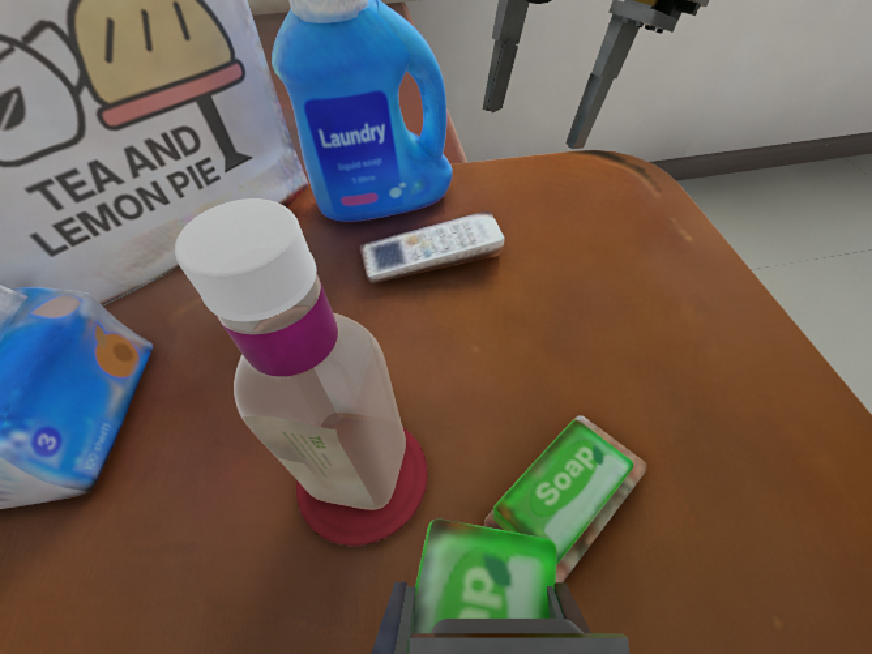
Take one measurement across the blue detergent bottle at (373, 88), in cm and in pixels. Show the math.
Real span ≈ 13.5 cm
Opposite edges: (294, 114), (439, 68)
Span in pixels = √((439 - 294)² + (114 - 68)²) = 152 px
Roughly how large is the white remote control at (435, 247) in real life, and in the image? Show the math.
Real span ≈ 13.4 cm
Opposite edges: (364, 265), (501, 231)
Span in pixels = √((501 - 364)² + (265 - 231)²) = 141 px
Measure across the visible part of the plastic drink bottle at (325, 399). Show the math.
Real span ≈ 6.9 cm
Opposite edges: (252, 430), (388, 374)
Span in pixels = √((388 - 252)² + (430 - 374)²) = 147 px
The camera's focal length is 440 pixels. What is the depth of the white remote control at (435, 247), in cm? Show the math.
Depth = focal length · real span / span in pixels = 440 · 13.4 / 141 = 41.8 cm
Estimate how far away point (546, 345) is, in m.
0.370
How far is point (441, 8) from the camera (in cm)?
116.8
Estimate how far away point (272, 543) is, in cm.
28.3
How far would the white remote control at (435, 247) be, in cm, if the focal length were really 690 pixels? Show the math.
Depth = focal length · real span / span in pixels = 690 · 13.4 / 141 = 65.6 cm
